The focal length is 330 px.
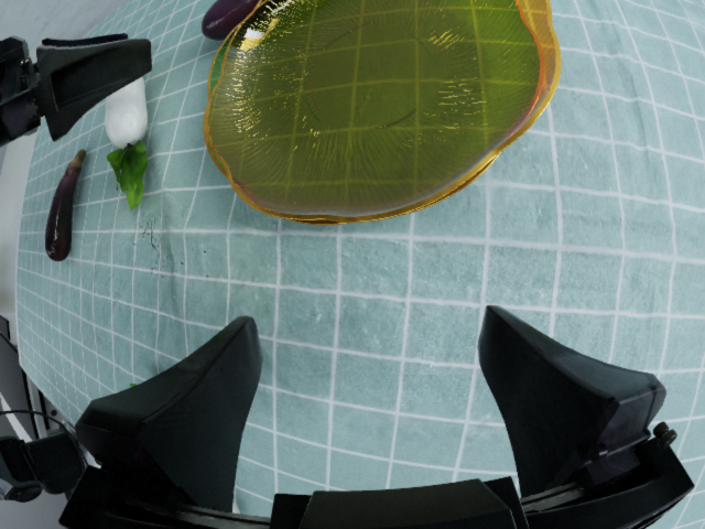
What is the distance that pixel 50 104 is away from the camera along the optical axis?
0.330 ft

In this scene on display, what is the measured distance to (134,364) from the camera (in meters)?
0.289

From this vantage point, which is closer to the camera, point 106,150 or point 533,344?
point 533,344

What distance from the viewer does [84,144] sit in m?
0.360

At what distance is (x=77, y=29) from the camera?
42.1 cm

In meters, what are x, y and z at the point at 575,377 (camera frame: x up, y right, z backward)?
(-0.026, 0.052, -0.061)

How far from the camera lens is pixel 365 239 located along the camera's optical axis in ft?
0.686

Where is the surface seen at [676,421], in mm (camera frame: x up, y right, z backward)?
(-117, 242, -136)

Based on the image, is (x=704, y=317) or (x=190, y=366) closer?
(x=190, y=366)

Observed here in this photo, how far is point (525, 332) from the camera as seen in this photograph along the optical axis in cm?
8.9

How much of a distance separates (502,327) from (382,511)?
0.085 m

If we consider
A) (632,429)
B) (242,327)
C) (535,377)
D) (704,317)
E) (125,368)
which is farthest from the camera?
(125,368)

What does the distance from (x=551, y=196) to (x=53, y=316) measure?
66.3 centimetres

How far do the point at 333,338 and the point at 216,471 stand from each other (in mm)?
151

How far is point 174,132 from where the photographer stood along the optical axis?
0.917 feet

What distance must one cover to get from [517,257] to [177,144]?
31.1 centimetres

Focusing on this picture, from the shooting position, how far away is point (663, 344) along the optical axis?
0.146 meters
